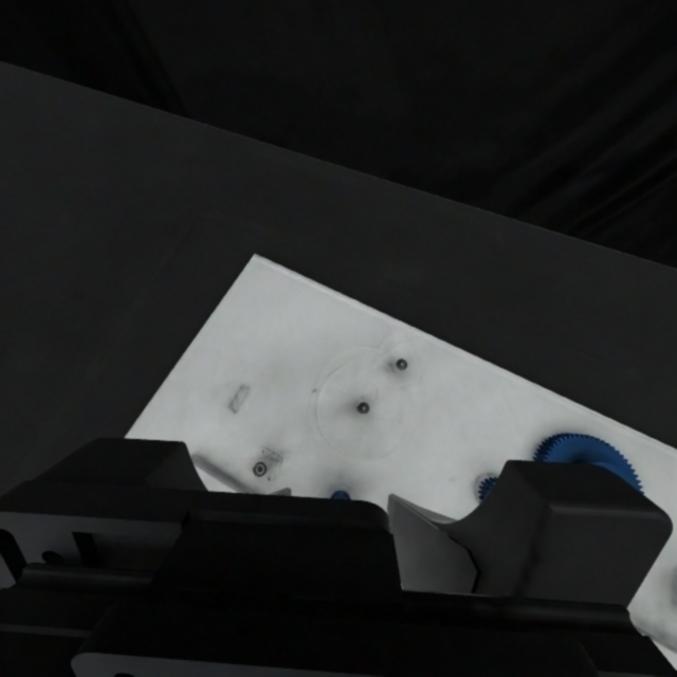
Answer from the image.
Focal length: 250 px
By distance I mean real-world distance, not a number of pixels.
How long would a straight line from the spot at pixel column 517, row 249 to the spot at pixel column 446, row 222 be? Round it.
Roughly 0.07 m.
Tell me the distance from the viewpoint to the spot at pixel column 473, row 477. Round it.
Roughly 0.17 m.
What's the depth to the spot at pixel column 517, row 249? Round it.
Roughly 0.22 m.
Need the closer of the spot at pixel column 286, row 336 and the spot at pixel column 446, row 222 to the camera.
The spot at pixel column 286, row 336.
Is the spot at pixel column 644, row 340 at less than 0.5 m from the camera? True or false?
True.
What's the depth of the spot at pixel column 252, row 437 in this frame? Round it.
Roughly 0.18 m.
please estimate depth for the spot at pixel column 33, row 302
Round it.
Roughly 0.22 m.
